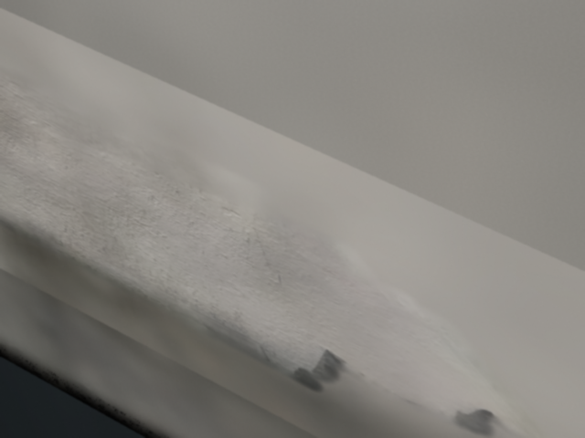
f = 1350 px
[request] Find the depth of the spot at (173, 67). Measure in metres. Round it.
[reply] It's 2.2 metres away.
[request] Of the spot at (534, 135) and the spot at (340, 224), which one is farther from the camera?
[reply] The spot at (340, 224) lies farther out.
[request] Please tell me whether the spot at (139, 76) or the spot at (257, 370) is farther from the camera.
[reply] The spot at (257, 370), by depth.
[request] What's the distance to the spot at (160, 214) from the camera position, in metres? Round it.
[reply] 2.6 metres from the camera.
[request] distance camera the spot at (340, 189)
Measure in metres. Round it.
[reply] It's about 2.2 metres away.
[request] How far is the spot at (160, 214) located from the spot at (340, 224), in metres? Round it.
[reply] Best guess: 0.5 metres.
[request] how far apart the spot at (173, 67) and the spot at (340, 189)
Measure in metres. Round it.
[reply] About 0.3 metres apart.
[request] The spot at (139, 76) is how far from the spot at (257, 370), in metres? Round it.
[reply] It's about 0.8 metres.
